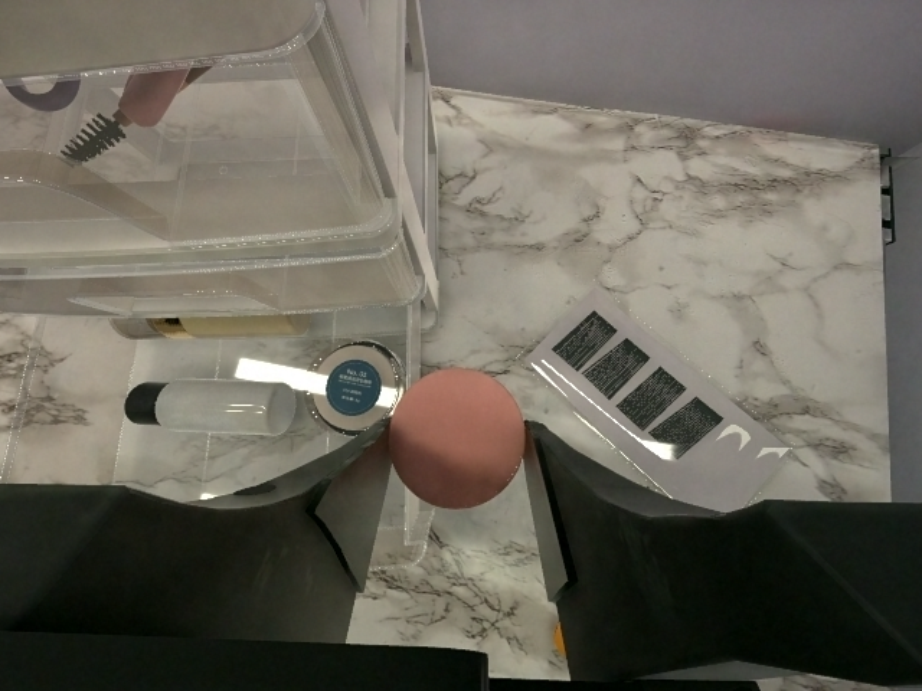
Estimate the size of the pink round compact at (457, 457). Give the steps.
Real span ≈ 5.5 cm
Edges: (457, 367), (457, 509)
Span in pixels = 509 - 367 = 142 px
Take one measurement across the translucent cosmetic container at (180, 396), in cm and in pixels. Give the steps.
Real span ≈ 3.2 cm
Edges: (224, 433), (226, 380)
Span in pixels = sqrt((226 - 224)^2 + (433 - 380)^2) = 53 px
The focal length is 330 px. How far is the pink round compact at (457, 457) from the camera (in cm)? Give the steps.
Depth = focal length * real span / span in pixels = 330 * 5.5 / 142 = 12.8 cm
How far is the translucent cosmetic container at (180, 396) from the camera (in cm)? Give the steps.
Depth = focal length * real span / span in pixels = 330 * 3.2 / 53 = 19.9 cm
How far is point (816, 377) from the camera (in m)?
0.23
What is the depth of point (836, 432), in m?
0.22
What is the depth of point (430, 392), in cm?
14.2
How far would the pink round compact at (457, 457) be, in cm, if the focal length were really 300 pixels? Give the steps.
Depth = focal length * real span / span in pixels = 300 * 5.5 / 142 = 11.6 cm
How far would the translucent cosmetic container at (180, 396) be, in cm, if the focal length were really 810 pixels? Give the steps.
Depth = focal length * real span / span in pixels = 810 * 3.2 / 53 = 48.9 cm
